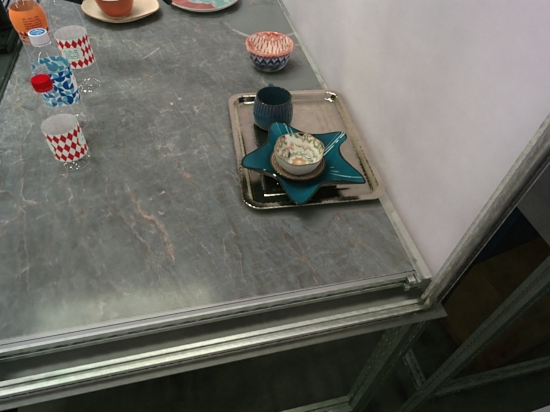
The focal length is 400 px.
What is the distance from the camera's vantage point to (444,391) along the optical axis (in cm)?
117.8

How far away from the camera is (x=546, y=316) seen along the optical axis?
1.223 metres

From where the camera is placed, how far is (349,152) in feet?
2.661

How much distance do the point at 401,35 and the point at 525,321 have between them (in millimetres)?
995

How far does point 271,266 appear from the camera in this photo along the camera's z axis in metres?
0.624

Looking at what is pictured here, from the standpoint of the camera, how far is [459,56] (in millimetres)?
524

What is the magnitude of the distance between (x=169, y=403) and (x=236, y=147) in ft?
3.262

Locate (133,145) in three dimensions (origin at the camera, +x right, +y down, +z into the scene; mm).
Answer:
(-277, -118, 793)

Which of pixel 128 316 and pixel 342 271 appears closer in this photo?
pixel 128 316

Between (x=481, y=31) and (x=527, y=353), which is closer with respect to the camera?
(x=481, y=31)

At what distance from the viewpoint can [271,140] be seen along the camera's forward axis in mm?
767

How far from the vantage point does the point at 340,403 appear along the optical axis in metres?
1.091

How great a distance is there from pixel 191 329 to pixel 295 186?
0.983 feet

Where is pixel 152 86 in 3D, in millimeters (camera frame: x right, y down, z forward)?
(-281, -274, 930)

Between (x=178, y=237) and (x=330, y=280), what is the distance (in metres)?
0.251

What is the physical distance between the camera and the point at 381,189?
2.377ft

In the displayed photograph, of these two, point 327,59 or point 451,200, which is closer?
point 451,200

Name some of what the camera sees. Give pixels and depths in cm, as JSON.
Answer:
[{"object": "small patterned bowl", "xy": [288, 153], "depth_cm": 76.2}, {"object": "dark blue mug", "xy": [269, 110], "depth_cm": 79.6}, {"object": "clear bottle", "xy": [68, 152], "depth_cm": 70.3}]
